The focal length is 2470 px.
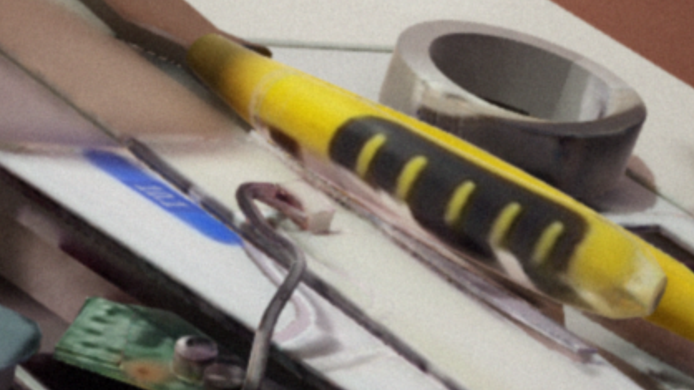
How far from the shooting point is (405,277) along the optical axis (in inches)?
17.76

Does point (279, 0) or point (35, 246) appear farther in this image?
point (279, 0)

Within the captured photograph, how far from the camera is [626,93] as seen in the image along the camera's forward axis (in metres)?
0.534

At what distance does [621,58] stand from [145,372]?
0.227 meters

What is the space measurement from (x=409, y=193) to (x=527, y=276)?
28mm

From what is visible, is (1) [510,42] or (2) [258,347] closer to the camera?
(2) [258,347]

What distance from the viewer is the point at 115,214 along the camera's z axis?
44.4 centimetres

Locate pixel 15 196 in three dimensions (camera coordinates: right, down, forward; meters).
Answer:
(-0.063, 0.000, 0.466)

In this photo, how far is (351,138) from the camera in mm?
471

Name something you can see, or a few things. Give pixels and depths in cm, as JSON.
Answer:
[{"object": "flat rectangular panel", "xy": [52, 156], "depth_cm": 46.0}]

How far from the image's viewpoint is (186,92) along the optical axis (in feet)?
1.656

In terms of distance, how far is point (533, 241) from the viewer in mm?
450

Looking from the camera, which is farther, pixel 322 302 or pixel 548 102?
pixel 548 102

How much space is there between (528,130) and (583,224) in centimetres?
5.8

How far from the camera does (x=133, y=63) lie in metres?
0.511

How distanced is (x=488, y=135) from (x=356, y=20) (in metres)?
0.082

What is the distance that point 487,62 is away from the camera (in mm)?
551

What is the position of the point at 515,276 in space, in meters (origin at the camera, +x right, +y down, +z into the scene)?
(0.031, 0.015, 0.455)
